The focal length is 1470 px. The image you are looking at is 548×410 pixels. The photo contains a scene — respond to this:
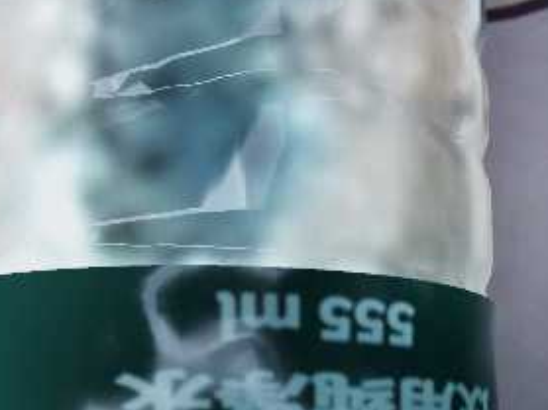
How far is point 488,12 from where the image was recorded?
19.1 cm

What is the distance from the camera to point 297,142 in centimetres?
13.9

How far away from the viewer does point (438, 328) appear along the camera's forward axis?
144mm

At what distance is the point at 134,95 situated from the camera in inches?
5.48

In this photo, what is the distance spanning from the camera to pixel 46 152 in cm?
14.0

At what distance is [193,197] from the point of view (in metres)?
0.136

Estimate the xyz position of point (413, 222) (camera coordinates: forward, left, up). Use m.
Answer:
(0.144, -0.014, -0.002)

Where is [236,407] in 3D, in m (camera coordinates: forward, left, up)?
(0.132, 0.003, -0.018)

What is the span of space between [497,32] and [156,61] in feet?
0.214

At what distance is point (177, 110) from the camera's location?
5.42 inches

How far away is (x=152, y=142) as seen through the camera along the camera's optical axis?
0.137 m

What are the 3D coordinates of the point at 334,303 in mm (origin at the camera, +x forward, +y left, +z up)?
(137, -6, -9)

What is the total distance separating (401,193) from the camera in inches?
5.64
